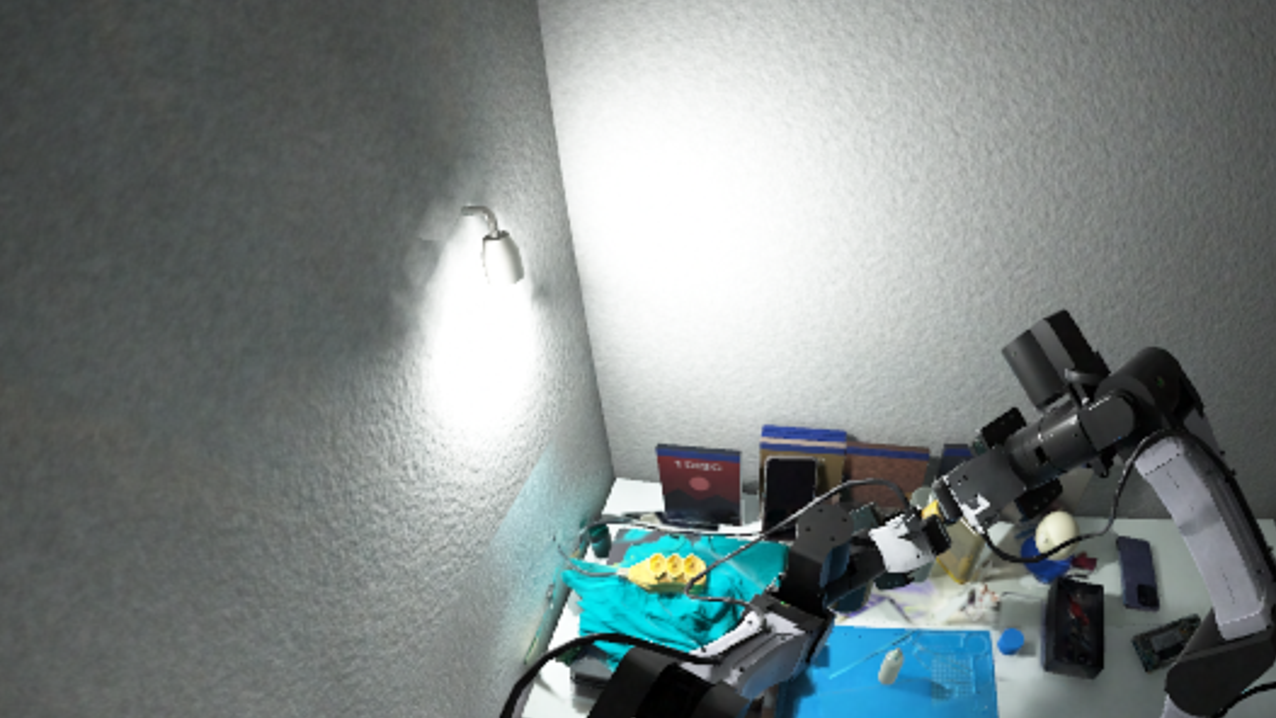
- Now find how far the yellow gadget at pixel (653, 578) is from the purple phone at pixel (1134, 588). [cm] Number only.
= 80.2
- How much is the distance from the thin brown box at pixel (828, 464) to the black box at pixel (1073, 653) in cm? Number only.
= 50.2
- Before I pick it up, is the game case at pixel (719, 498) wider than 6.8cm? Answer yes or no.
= Yes
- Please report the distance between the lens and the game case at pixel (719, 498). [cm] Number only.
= 97.1
